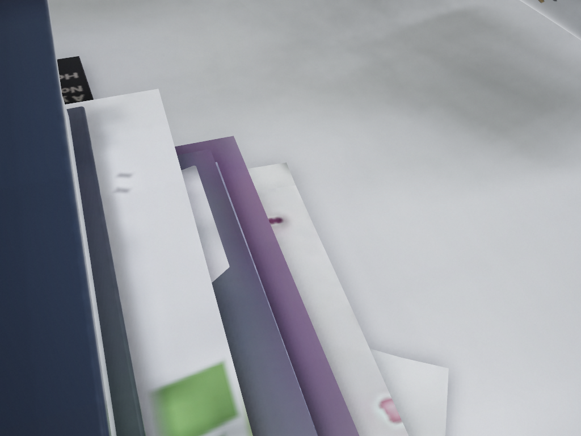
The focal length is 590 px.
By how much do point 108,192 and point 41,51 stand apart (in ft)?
0.133

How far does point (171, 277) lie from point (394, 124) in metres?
0.138

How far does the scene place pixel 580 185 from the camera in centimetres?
21.1

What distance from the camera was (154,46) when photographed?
0.266m

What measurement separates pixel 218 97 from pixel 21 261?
17.7cm

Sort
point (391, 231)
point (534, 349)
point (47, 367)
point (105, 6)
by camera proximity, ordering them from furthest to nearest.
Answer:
point (105, 6) → point (391, 231) → point (534, 349) → point (47, 367)

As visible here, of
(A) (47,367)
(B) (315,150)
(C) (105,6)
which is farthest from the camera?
(C) (105,6)

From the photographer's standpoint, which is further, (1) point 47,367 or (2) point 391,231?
(2) point 391,231

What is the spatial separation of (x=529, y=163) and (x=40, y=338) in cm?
19.5

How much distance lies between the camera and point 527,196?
0.676 feet

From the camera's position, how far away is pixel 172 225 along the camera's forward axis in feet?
0.433

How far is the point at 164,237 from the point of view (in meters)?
0.130

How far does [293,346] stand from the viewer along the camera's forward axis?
12.8 cm

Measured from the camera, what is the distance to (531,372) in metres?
0.158

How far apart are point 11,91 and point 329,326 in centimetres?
8.5

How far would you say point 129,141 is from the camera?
153 mm

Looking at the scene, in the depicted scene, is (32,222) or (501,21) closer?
(32,222)

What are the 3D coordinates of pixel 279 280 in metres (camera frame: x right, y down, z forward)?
(-0.003, 0.015, 0.141)

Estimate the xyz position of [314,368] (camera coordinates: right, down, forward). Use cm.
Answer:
(0.5, 3.2, 12.5)

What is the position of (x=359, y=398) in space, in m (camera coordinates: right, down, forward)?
(0.015, 0.040, 0.129)

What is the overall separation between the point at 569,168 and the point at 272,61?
130 millimetres

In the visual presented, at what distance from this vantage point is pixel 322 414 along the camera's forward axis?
0.117 metres

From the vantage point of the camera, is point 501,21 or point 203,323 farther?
point 501,21
